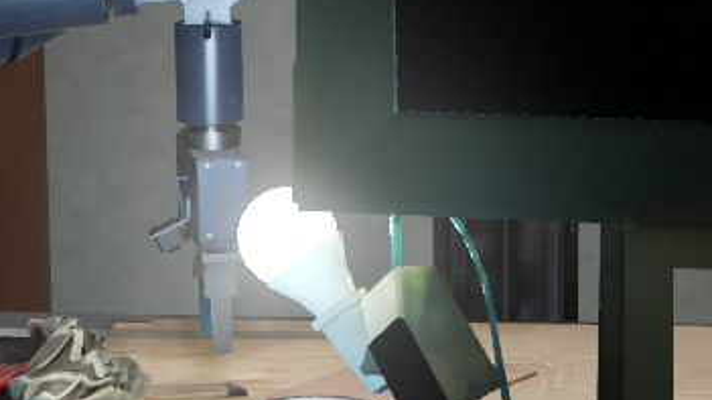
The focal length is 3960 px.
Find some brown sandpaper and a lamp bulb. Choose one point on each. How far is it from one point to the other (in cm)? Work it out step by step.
Brown sandpaper: pixel (171, 394), depth ~ 339.6 cm
Lamp bulb: pixel (303, 258), depth ~ 274.0 cm
Difference across the image ~ 13.7 cm
Depth difference = 339.6 - 274.0 = 65.6 cm
Total distance = sqrt(difference across the image**2 + depth difference**2) = sqrt(13.7**2 + 65.6**2) = 67.0 cm
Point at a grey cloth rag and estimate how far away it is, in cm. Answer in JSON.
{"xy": [94, 382], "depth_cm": 337.7}
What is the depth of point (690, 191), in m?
2.655
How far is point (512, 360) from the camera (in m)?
3.514
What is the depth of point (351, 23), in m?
2.673
